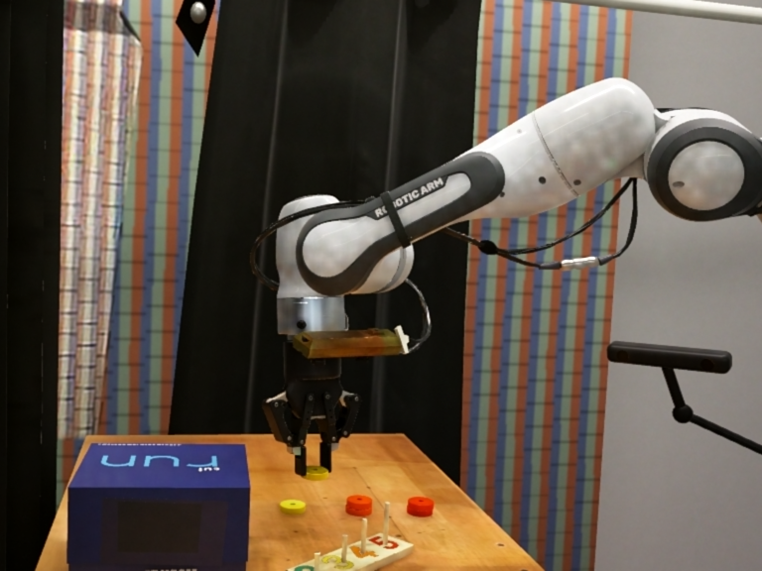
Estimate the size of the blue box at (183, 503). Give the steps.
Actual size ≈ 19.0 cm
Opposite edges: (67, 502), (249, 505)
Size in pixels = √((249 − 67)² + (505 − 502)²) = 182 px
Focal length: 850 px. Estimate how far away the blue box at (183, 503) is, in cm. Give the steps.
Distance = focal length × actual size / size in pixels = 850 × 19.0 / 182 = 88.7 cm
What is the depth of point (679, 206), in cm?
84.6
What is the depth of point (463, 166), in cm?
92.3
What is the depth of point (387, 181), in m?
1.72
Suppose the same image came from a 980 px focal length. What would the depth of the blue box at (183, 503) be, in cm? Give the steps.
Distance = focal length × actual size / size in pixels = 980 × 19.0 / 182 = 102.3 cm
